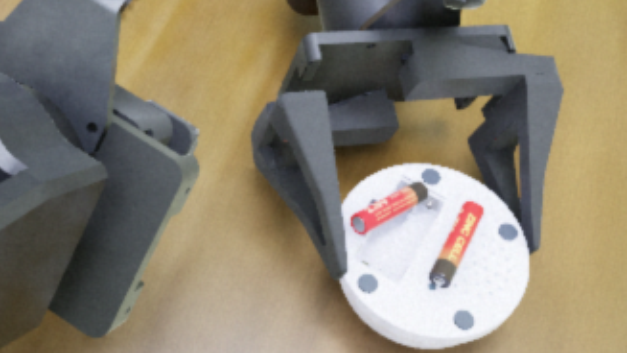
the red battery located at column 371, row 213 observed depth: 394 millimetres
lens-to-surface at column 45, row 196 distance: 215 millimetres
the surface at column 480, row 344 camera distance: 426 millimetres
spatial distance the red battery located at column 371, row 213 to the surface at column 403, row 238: 30 millimetres
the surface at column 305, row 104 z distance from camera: 375 millimetres
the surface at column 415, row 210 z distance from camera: 426 millimetres
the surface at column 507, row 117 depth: 424 millimetres
